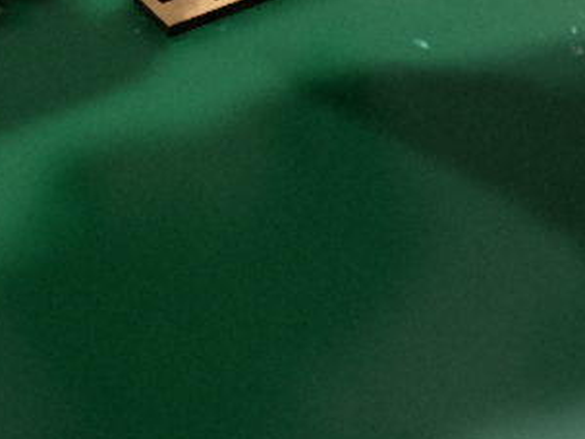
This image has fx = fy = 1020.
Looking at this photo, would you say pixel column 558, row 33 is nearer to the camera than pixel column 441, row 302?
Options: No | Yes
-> No
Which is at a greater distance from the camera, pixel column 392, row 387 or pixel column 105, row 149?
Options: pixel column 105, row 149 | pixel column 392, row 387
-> pixel column 105, row 149
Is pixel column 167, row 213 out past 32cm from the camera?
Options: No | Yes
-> No
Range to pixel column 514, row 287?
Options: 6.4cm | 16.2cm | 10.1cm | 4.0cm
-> 16.2cm
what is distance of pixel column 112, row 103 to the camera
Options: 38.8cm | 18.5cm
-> 18.5cm
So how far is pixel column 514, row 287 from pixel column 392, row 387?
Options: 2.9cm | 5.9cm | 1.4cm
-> 2.9cm
